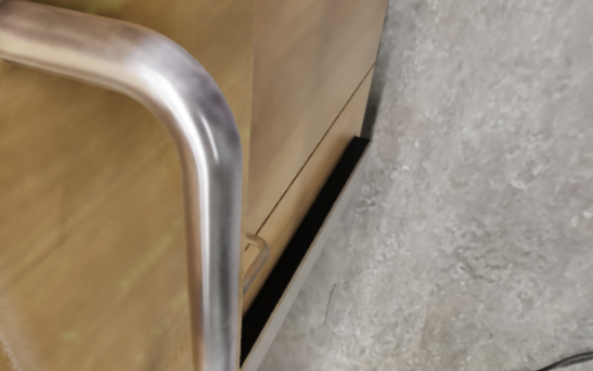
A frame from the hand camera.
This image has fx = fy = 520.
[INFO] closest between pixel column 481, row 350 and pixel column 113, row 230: pixel column 113, row 230
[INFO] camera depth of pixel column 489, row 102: 0.844 meters
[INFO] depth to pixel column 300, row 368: 0.792 meters
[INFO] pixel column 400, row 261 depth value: 1.070 meters
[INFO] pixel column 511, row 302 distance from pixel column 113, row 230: 1.049 meters
